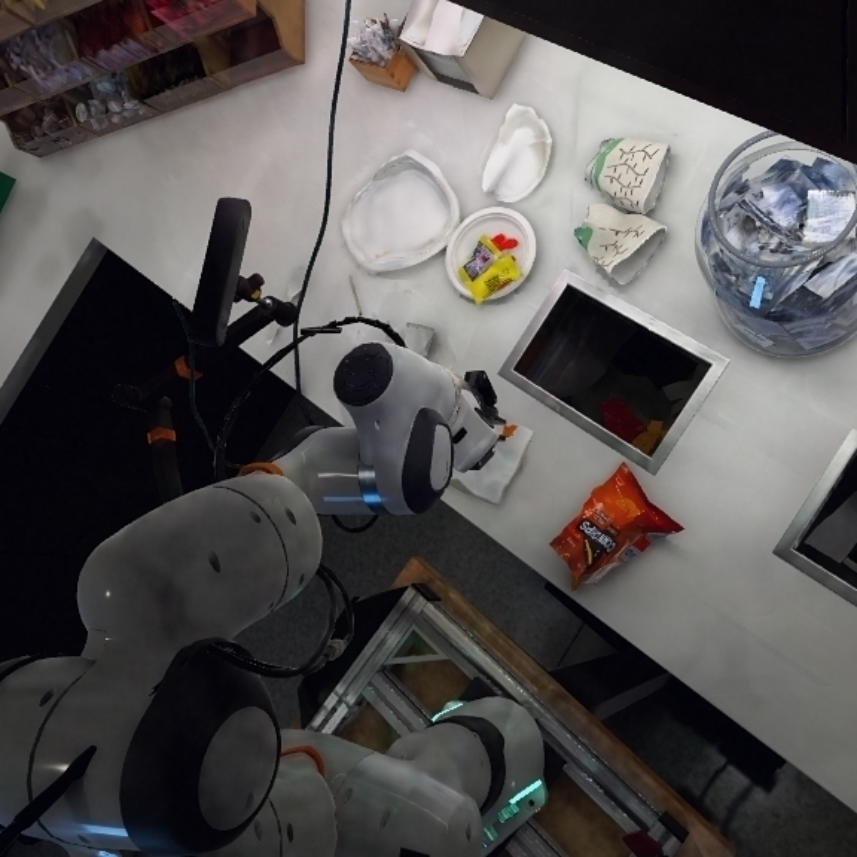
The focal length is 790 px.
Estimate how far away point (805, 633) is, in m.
0.97
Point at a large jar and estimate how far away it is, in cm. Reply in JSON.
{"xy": [827, 295], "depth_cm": 85.5}
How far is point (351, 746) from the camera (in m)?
0.78
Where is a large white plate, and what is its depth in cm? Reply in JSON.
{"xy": [406, 212], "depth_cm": 129.1}
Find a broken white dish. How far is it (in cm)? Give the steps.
Position in the image: (512, 161)
Endpoints: (502, 200), (536, 115)
Apparent size = √((536 − 502)² + (200 − 115)²) = 92 px
Actual size ≈ 14.5 cm
Depth = focal length × actual size ÷ apparent size = 790 × 14.5 ÷ 92 = 124.5 cm
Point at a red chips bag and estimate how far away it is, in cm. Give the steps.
Position in the image: (600, 536)
Endpoints: (570, 569), (648, 500)
Apparent size = √((648 − 570)² + (569 − 500)²) = 104 px
Actual size ≈ 13.5 cm
Depth = focal length × actual size ÷ apparent size = 790 × 13.5 ÷ 104 = 102.5 cm
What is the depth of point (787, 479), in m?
1.01
